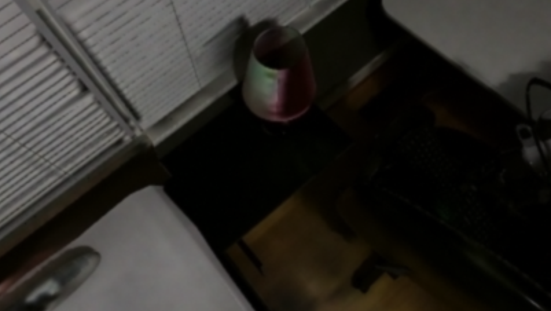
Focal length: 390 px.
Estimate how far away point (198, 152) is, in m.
1.19
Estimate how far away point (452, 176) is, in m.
1.12
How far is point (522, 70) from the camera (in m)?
1.09
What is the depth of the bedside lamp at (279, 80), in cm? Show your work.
True span ≈ 18.2 cm
Opposite edges: (246, 72), (315, 90)
Apparent span = sqrt((315 - 246)^2 + (90 - 72)^2) = 71 px
Distance from the camera = focal length * true span / apparent span = 390 * 18.2 / 71 = 100.0 cm
